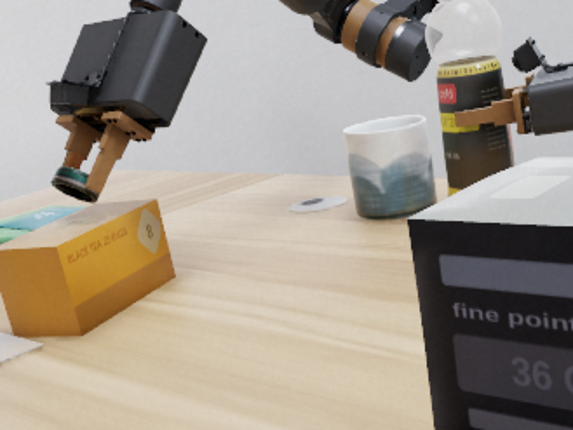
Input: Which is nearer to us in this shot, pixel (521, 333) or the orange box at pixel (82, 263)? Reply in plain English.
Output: Closer: pixel (521, 333)
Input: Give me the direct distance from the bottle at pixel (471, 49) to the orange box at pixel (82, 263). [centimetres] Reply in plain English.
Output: roughly 39.4 cm
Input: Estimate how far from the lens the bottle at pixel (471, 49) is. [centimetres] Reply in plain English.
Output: Roughly 85.0 cm.
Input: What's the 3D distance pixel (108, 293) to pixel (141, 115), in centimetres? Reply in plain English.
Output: Best guess: 15.6 cm.
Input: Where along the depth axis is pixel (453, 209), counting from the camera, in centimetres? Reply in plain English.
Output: Looks like 25.1 cm.
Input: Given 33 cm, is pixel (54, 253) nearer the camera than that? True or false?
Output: False.
